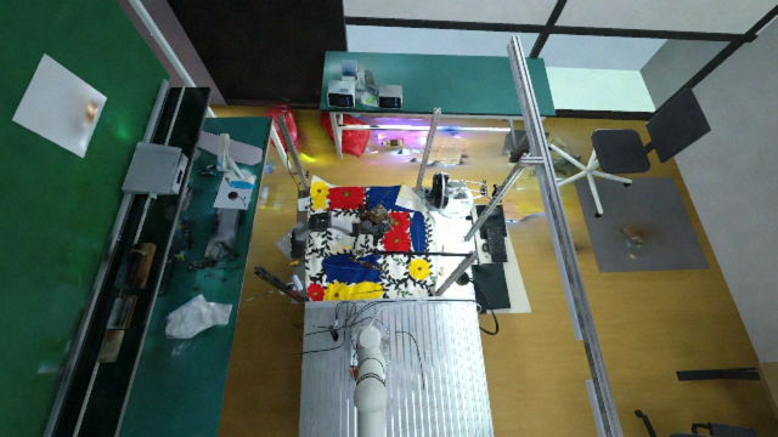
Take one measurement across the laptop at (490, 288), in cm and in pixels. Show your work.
Physical size ≈ 29.3 cm
Endpoints: (486, 263), (494, 309)
Apparent size = sqrt((494 - 486)^2 + (309 - 263)^2) = 47 px
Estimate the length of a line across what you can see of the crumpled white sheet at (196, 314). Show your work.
Physical size ≈ 20.4 cm
Endpoints: (191, 299), (202, 329)
Apparent size = sqrt((202 - 191)^2 + (329 - 299)^2) = 32 px
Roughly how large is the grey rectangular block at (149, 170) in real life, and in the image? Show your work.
Physical size ≈ 25.8 cm
Endpoints: (130, 164), (173, 177)
Apparent size = sqrt((173 - 130)^2 + (177 - 164)^2) = 45 px
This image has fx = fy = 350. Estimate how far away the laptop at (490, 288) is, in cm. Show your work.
Distance from the camera = focal length * physical size / apparent size = 350 * 29.3 / 47 = 218.2 cm
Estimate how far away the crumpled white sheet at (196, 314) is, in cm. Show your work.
Distance from the camera = focal length * physical size / apparent size = 350 * 20.4 / 32 = 223.1 cm
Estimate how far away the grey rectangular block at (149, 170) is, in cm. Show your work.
Distance from the camera = focal length * physical size / apparent size = 350 * 25.8 / 45 = 200.7 cm
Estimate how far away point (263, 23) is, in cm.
276.3
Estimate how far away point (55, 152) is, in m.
1.61
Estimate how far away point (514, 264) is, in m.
2.30
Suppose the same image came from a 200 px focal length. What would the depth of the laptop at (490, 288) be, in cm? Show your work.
Distance from the camera = focal length * physical size / apparent size = 200 * 29.3 / 47 = 124.7 cm
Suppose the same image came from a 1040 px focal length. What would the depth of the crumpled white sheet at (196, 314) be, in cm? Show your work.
Distance from the camera = focal length * physical size / apparent size = 1040 * 20.4 / 32 = 663.0 cm
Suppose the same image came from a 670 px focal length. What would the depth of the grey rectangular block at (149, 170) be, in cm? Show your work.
Distance from the camera = focal length * physical size / apparent size = 670 * 25.8 / 45 = 384.1 cm
